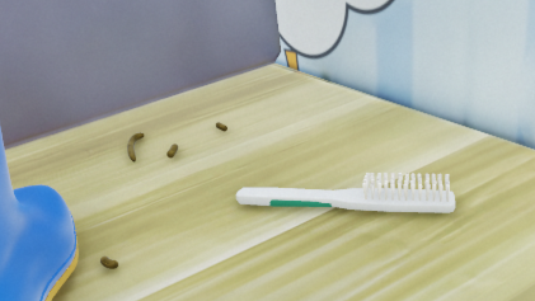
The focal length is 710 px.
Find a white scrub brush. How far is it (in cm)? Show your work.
Location: (372, 198)
Edge pixels: (241, 188), (453, 193)
Apparent size = sqrt((453 - 241)^2 + (193 - 188)^2) = 212 px
Physical size: about 17.9 cm
Distance from the camera = focal length * physical size / apparent size = 710 * 17.9 / 212 = 59.9 cm
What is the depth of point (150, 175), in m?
0.696
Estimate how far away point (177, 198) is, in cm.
64.5
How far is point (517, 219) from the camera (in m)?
0.551
